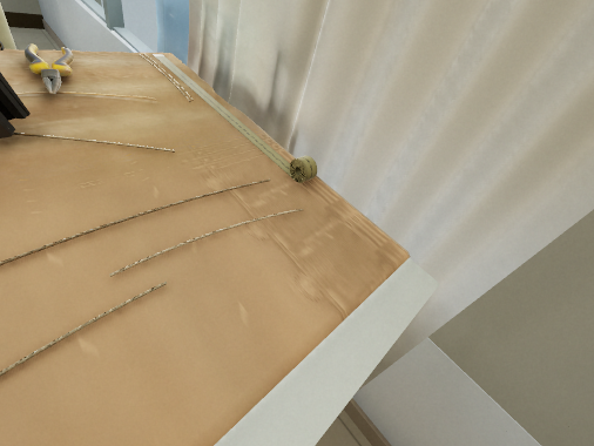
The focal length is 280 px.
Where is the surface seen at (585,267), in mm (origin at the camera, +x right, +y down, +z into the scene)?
(350, 52, 345)

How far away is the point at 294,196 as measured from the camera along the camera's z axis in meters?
0.339

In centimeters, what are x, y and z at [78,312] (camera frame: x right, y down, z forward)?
(-14.7, 5.9, 19.7)

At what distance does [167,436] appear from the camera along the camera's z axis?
168 mm

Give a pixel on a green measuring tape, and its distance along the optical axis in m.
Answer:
(304, 168), 0.338 m

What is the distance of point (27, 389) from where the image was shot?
0.165 meters

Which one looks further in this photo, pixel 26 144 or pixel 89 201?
pixel 26 144

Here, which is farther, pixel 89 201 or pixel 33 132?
pixel 33 132

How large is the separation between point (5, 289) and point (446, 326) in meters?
0.582

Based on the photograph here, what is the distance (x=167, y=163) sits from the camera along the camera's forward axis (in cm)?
32.1

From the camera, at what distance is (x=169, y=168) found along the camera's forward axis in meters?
0.317

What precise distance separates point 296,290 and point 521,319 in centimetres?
37.9

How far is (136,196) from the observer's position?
0.277 meters

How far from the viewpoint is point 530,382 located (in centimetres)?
44.9

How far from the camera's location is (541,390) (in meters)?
0.441

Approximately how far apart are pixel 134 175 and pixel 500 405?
661mm

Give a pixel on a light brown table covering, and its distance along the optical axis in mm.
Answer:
(49, 410), 162 mm

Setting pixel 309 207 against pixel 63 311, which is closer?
pixel 63 311

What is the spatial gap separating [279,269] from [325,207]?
4.39 inches
